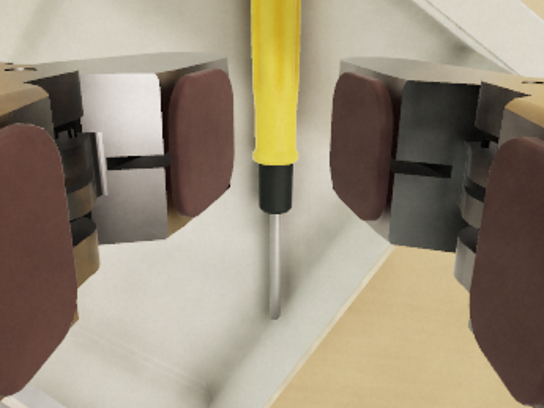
### The yellow handled screwdriver at pixel <273, 185> — depth?
A: 24.1 centimeters B: 49.8 centimeters
A

### What's the distance from my viewpoint to the surface at <525, 11>?
A: 196.5 centimeters B: 40.7 centimeters C: 18.5 centimeters D: 89.4 centimeters
C

### Between the surface at <182, 268> and the yellow handled screwdriver at pixel <273, 185>, what's the distance?
A: 6.6 centimeters B: 3.8 centimeters C: 2.2 centimeters
A

### Please report the distance between the lens and the surface at <182, 268>.
A: 27.1 centimeters B: 11.0 centimeters C: 17.3 centimeters D: 7.1 centimeters
A

